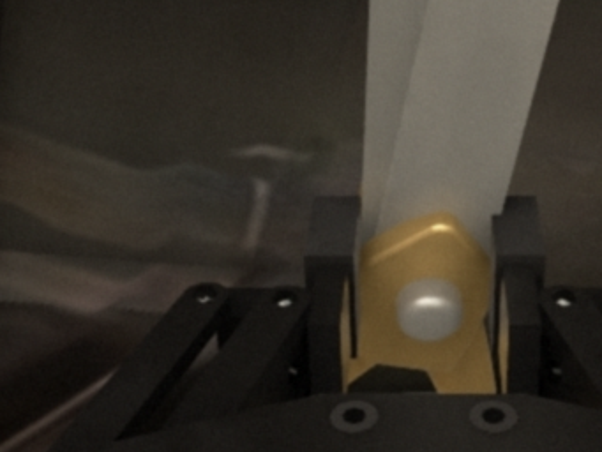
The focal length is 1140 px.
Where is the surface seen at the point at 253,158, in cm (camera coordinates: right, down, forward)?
(-1.3, -2.0, 33.6)

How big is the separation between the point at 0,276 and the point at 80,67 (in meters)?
0.076

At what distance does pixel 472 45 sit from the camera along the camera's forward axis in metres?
0.145

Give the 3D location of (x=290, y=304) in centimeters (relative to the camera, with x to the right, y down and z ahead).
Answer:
(-0.1, 1.0, 14.9)

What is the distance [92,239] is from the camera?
13.97 inches

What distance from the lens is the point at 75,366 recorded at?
1.127 feet

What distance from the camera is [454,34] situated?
14.5 cm

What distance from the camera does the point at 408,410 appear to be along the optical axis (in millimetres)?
125

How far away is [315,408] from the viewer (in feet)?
0.415

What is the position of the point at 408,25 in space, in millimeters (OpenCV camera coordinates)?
(14, -26, 147)

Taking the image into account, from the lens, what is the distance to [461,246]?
0.166 m

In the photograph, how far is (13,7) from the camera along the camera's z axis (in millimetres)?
299

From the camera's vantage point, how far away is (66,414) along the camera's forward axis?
0.332 m
